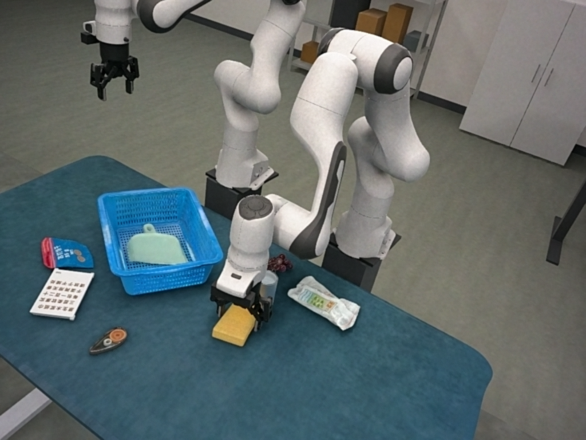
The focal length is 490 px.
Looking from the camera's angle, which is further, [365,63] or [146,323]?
[146,323]

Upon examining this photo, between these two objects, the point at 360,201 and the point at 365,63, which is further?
the point at 360,201

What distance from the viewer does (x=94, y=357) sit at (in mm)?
1048

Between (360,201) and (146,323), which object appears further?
(360,201)

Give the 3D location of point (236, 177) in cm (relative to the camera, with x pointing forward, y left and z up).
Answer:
(165.6, 18.9, 14.3)

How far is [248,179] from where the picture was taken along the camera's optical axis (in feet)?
5.46

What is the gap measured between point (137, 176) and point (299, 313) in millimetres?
761

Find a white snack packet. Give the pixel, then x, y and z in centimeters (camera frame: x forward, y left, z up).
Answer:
(343, 314), at (122.9, -12.4, -23.4)

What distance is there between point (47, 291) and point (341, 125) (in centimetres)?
77.5

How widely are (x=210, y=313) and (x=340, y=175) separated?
0.47 metres

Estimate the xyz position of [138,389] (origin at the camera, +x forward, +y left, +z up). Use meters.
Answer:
(1.004, 0.313, -0.343)

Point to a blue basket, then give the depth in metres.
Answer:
(198, 229), 1.350 metres

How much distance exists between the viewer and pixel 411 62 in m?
1.02

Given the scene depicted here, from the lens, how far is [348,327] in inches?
47.42

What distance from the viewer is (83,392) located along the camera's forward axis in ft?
3.21

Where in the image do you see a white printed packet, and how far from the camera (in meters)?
(57, 302), 1.130 meters

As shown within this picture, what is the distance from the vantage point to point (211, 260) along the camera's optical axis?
3.940 ft

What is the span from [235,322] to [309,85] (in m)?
0.56

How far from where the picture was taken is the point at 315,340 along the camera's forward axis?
3.899 ft

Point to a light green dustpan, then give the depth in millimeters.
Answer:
(162, 254), 1315 millimeters

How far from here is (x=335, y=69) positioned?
38.19 inches
